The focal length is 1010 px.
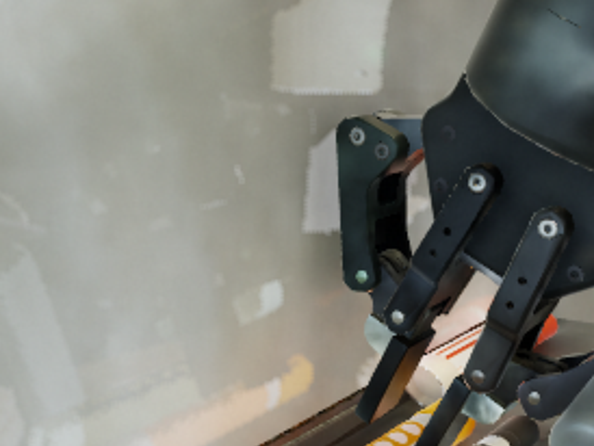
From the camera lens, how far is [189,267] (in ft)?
1.014

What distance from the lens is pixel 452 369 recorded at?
1.445 feet

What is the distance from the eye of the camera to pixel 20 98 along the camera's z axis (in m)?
0.246

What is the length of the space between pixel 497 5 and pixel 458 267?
8.7 centimetres

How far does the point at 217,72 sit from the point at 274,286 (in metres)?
0.081

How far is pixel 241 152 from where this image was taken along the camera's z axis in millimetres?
324

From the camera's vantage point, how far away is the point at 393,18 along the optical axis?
39.3 cm

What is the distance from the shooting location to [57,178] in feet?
0.850

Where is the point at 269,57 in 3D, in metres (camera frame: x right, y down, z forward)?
(-0.009, -0.054, 0.330)

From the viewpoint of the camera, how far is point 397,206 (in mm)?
358

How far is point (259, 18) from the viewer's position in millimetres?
322

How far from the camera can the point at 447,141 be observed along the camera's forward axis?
12.76 inches

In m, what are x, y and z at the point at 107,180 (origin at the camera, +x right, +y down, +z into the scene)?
(-0.052, -0.012, 0.275)

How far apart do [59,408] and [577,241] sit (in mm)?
159

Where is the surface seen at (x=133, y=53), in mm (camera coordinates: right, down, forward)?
(-45, -47, 277)

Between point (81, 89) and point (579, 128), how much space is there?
0.132 m
